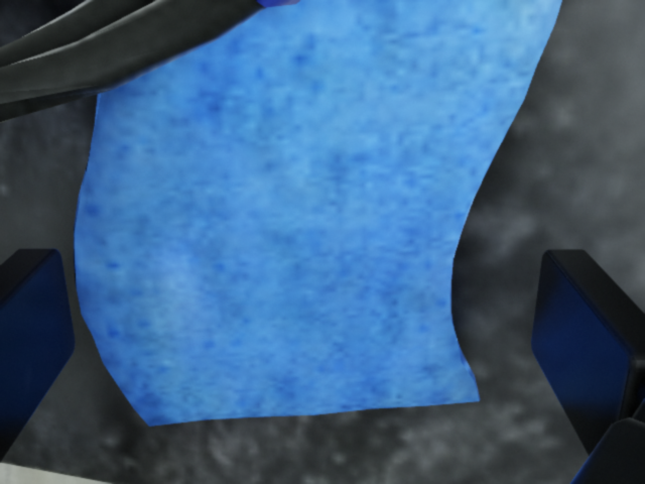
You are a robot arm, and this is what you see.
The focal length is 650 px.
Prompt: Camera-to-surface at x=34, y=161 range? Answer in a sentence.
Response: The distance from the camera to the surface at x=34, y=161 is 152 mm.

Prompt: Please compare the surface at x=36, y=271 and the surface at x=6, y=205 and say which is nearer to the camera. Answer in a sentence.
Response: In the comparison between the surface at x=36, y=271 and the surface at x=6, y=205, the closer to the camera is the surface at x=36, y=271.

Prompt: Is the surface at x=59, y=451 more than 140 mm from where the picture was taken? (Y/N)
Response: Y

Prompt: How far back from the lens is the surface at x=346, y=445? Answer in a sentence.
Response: The surface at x=346, y=445 appears at a camera distance of 167 mm.

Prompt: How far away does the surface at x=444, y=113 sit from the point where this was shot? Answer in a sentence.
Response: The z-distance from the camera to the surface at x=444, y=113 is 103 mm.

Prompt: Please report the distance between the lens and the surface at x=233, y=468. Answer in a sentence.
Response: Along the camera's viewing axis, the surface at x=233, y=468 is 173 mm out.

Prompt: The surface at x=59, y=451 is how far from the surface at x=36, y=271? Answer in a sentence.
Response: The real-world distance between the surface at x=36, y=271 and the surface at x=59, y=451 is approximately 93 mm.

